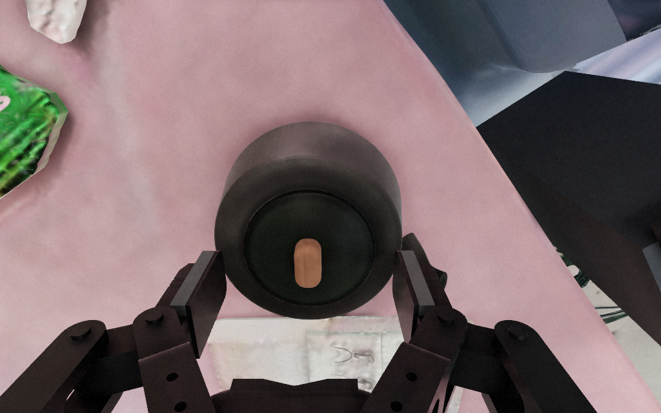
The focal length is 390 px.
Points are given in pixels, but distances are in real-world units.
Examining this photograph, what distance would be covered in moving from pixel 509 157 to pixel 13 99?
42.3 centimetres

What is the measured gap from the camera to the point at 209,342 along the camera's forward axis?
0.875 ft

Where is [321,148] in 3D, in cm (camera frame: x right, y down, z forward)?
(-0.4, -2.5, 16.8)

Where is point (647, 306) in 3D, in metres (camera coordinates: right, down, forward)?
(0.240, 0.076, 0.292)

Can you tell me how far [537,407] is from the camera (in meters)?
0.087

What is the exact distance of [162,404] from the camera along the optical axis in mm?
81

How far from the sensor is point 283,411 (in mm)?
86

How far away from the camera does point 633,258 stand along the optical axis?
0.858ft

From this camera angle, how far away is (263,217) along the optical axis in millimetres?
165

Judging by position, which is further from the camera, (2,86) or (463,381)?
(2,86)

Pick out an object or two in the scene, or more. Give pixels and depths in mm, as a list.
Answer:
- black lid [284,242]: 167 mm

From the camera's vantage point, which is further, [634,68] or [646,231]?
[634,68]

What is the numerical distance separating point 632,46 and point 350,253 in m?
0.572

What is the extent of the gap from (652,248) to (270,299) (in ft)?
0.776

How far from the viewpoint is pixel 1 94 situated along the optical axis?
190 millimetres

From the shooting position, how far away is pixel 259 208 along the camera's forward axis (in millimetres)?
168

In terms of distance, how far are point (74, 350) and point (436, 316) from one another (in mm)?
100

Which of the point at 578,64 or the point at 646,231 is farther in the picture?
the point at 578,64
